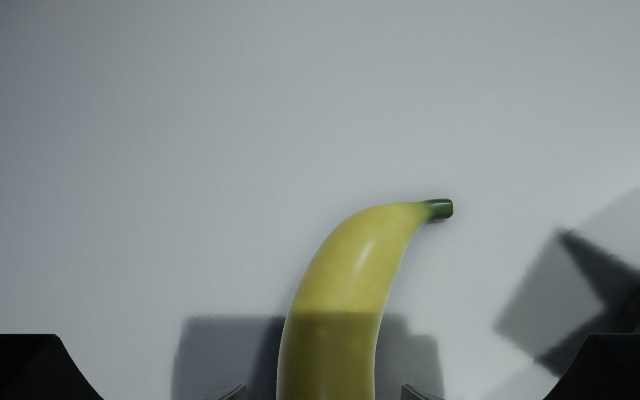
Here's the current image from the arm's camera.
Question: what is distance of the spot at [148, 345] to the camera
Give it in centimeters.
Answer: 19.9 cm

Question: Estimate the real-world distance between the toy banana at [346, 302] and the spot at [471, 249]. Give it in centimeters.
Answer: 7.2 cm

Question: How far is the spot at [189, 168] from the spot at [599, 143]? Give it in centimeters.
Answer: 21.1 cm

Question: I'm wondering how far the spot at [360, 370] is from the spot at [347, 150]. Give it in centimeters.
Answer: 11.5 cm

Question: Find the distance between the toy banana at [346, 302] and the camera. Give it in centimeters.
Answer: 15.8 cm

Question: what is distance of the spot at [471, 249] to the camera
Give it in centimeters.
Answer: 19.5 cm

